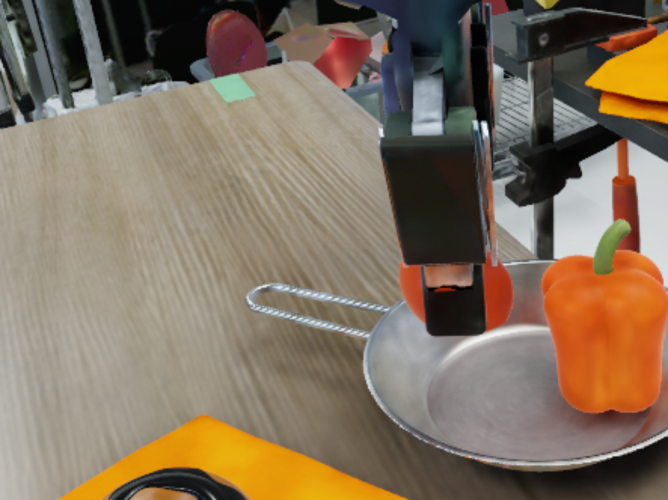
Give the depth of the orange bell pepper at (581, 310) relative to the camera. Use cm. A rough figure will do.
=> about 37 centimeters
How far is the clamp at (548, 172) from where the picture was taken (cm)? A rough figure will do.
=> about 74 centimeters
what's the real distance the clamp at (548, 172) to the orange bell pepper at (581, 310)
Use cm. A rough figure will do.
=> about 38 centimeters
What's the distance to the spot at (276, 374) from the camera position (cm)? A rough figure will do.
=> about 45 centimeters
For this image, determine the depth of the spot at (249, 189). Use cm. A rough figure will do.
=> about 63 centimeters
